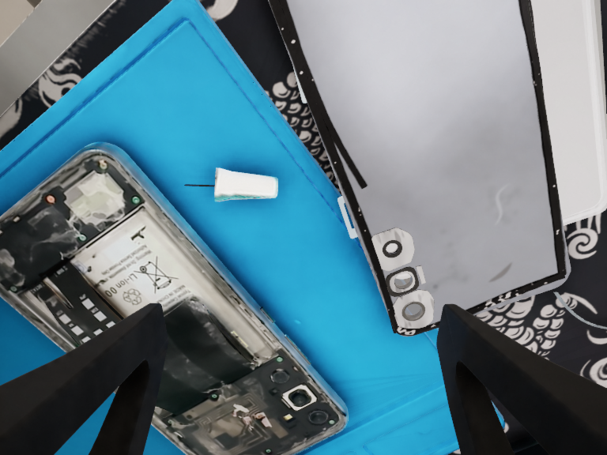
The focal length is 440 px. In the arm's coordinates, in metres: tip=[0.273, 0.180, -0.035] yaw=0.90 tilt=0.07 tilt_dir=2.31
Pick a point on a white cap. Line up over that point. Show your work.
White cap: pixel (231, 183)
Where the gripper would land: (300, 227)
Offset right in the picture: about -0.024 m
Offset up in the picture: about 0.022 m
Picture right, in the arm's axes = (cos(yaw), sin(yaw)) = (cos(0.90), sin(0.90)) = (0.622, 0.783)
Picture up, in the arm's axes = (-sin(yaw), cos(yaw)) = (-0.783, 0.622)
Move = offset right * picture right + offset up * picture up = -0.024 * (0.622, 0.783) + 0.022 * (-0.783, 0.622) = (-0.032, -0.005) m
Goal = tip + move = (0.273, 0.180) + (-0.032, -0.005) = (0.241, 0.175) m
Length of the move = sqrt((-0.032)^2 + (-0.005)^2) = 0.032 m
Lined up before the move (within 0.02 m)? 0.032 >= 0.02, so no
